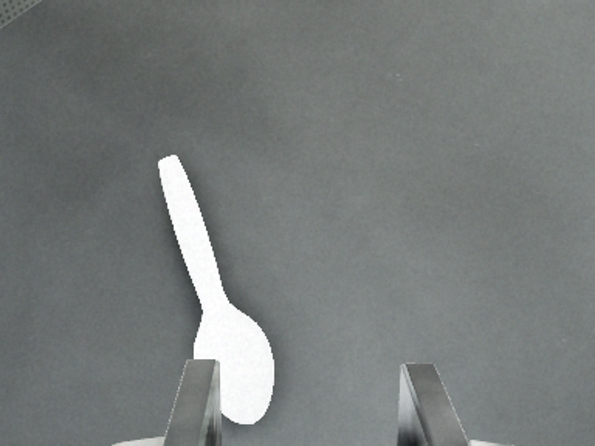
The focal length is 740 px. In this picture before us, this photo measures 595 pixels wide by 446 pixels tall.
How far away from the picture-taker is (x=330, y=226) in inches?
13.50

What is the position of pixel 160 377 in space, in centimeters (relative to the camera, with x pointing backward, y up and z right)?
(-29.6, -6.2, -5.5)

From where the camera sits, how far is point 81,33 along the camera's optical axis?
1.357ft

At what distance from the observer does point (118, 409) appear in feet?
0.94

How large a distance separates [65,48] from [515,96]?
248 millimetres

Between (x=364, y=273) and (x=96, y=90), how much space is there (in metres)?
0.17

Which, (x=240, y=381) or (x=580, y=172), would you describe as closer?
(x=240, y=381)

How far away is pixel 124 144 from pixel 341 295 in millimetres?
135

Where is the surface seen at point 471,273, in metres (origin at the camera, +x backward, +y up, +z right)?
(-0.331, -0.023, 0.078)

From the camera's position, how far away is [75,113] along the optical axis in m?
0.38

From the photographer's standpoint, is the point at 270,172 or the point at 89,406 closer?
the point at 89,406

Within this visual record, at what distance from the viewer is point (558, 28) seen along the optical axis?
0.43 meters

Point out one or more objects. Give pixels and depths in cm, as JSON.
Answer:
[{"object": "white spoon", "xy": [234, 330], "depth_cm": 30.4}]

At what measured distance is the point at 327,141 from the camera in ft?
1.23

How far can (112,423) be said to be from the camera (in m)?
0.28

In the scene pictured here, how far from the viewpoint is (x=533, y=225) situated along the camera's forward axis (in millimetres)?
349

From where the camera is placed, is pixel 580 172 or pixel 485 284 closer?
pixel 485 284
